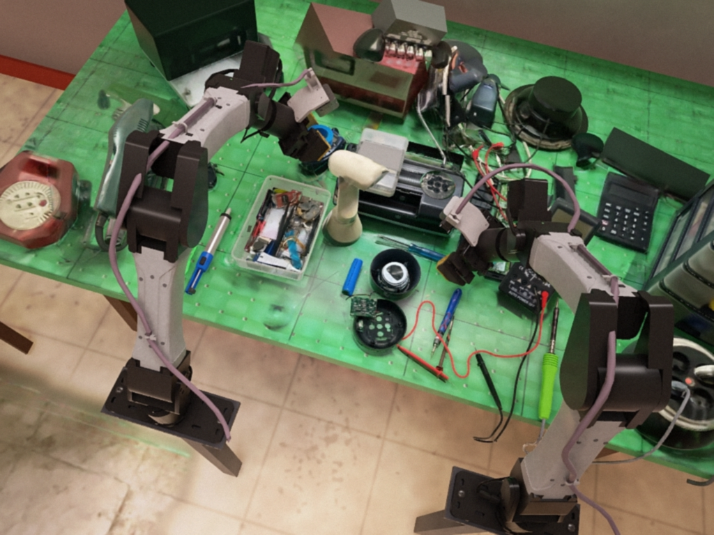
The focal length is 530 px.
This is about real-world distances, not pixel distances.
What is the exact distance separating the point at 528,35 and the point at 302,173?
80.6 cm

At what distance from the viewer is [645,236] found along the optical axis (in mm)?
1109

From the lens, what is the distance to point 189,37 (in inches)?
44.12

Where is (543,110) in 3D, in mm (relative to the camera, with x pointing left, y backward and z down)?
(-415, -1182, -350)

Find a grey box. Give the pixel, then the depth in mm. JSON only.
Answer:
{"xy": [425, 28], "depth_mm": 1068}

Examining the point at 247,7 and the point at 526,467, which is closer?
the point at 526,467

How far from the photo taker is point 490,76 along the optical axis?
4.005 feet

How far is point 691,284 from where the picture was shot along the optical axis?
0.938 m

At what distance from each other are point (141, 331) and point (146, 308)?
44 mm

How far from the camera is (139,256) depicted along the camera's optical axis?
0.664m

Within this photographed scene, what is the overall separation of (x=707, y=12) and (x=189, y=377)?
1.431 metres

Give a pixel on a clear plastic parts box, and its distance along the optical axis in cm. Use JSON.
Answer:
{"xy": [269, 180], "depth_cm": 108.0}

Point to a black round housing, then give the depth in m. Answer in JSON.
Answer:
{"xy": [362, 338], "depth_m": 0.974}

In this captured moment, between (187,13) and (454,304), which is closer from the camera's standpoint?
(454,304)

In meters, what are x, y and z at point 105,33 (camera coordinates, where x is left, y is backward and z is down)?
(0.894, -1.889, -0.835)

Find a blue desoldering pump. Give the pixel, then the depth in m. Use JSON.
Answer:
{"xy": [215, 236], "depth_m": 1.028}

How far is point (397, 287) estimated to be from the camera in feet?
3.306

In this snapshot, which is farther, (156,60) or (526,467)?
(156,60)

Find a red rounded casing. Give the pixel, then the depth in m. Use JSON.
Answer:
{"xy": [33, 184], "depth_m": 1.022}

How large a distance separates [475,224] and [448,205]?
5.5 cm

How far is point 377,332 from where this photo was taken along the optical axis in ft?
3.219

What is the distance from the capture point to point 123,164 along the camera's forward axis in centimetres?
62.2
